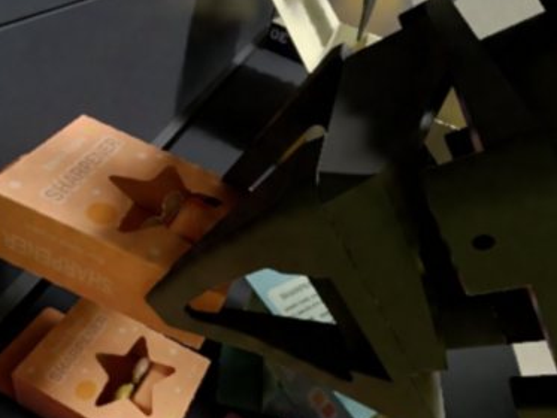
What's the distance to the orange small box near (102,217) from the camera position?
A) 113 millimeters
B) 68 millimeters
A
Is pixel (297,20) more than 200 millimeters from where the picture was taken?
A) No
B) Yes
B
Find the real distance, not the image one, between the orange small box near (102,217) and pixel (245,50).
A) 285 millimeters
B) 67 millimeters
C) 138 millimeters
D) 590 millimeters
D
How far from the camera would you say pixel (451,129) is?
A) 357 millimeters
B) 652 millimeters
A
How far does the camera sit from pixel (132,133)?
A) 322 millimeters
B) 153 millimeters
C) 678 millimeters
A
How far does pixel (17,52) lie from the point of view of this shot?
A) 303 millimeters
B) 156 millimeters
B
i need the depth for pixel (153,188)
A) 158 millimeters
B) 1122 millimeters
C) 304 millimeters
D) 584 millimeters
A
